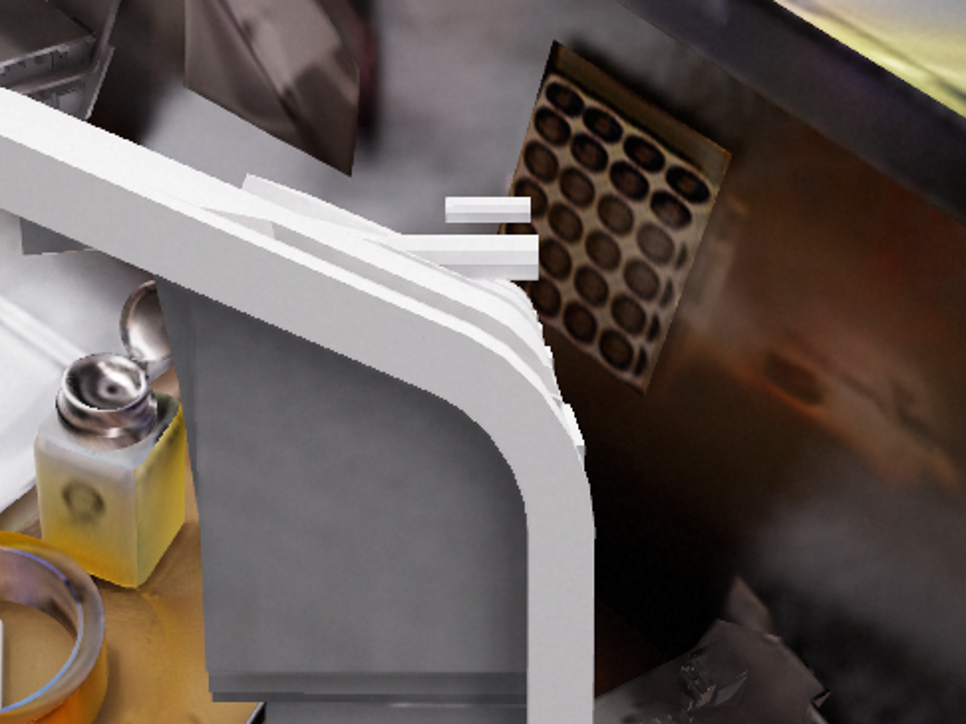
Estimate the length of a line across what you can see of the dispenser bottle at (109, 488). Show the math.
Actual size ≈ 6.6 cm
Opposite edges: (37, 488), (184, 488)
Size in the image = 184 - 37 = 147 px
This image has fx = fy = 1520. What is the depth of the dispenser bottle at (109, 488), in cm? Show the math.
Depth = focal length × actual size / size in the image = 1520 × 6.6 / 147 = 68.2 cm
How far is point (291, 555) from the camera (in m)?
0.063
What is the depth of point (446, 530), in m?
0.063
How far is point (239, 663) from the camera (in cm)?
6.4
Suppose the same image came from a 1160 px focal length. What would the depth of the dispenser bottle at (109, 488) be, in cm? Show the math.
Depth = focal length × actual size / size in the image = 1160 × 6.6 / 147 = 52.1 cm
